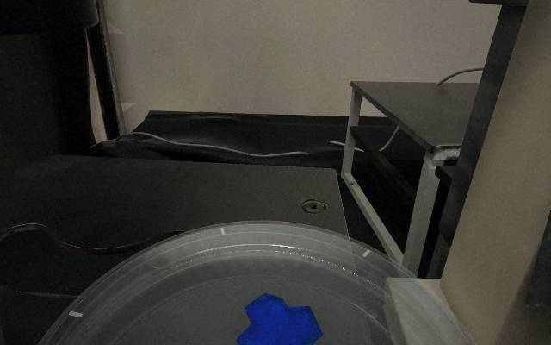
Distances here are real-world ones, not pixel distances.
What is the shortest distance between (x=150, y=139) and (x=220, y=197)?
595 mm

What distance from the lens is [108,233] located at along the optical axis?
5.42 inches

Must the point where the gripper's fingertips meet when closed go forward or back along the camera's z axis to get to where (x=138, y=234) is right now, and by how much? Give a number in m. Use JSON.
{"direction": "forward", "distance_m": 0.053}

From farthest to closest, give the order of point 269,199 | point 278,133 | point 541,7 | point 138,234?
point 278,133 → point 269,199 → point 138,234 → point 541,7

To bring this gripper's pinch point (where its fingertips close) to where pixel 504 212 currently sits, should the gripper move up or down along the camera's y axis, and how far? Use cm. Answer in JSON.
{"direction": "up", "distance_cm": 2.0}

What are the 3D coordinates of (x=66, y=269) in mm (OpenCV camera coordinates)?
(-223, 103, 382)

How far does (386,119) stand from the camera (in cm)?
89.7

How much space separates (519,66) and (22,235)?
0.511 m

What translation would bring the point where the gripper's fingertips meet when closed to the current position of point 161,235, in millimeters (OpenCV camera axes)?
(-47, -6, 54)

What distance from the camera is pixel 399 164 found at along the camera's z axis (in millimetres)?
652

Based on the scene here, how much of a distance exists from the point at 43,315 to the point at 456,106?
0.437 m

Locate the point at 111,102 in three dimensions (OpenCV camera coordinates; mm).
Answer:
(-395, -169, 861)

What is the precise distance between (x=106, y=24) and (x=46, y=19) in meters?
0.861

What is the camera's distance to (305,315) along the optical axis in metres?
0.081

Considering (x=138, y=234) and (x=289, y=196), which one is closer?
(x=138, y=234)

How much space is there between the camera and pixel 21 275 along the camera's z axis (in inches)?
14.64

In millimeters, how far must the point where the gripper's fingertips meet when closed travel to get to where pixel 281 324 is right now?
7

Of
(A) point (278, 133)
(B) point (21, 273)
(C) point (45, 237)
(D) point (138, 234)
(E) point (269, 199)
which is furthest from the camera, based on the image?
(A) point (278, 133)

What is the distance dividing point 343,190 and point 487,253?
0.458 m

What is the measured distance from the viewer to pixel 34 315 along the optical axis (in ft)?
0.338

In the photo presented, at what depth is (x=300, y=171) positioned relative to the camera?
0.624ft

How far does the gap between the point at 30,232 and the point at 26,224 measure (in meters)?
0.362

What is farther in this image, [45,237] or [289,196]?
[45,237]

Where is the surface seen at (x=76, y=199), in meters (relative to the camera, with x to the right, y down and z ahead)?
(-0.088, 0.012, 0.157)

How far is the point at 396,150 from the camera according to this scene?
710 millimetres

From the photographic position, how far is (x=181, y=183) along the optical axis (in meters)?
0.174

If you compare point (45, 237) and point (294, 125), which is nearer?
point (45, 237)
